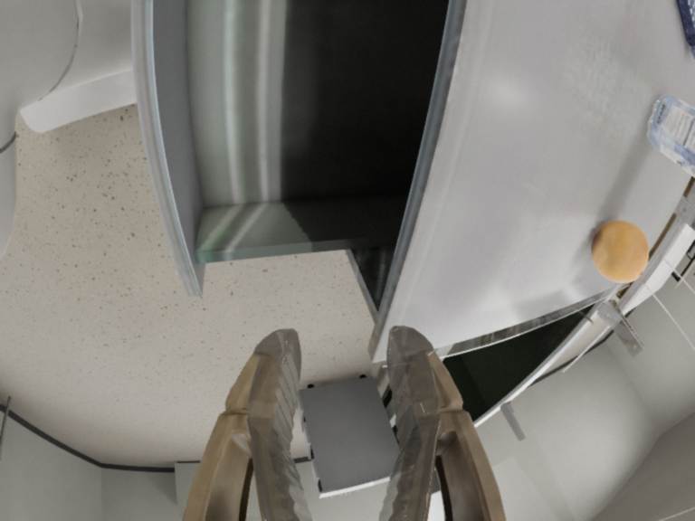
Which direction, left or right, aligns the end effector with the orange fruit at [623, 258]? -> right
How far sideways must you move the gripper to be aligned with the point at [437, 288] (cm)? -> 7.3 to the right
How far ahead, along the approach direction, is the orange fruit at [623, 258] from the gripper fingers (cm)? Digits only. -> 9.0
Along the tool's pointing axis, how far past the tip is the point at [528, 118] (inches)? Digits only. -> 3.4
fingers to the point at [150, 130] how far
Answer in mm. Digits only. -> 217
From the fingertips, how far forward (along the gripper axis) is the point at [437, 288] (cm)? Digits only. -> 8.7
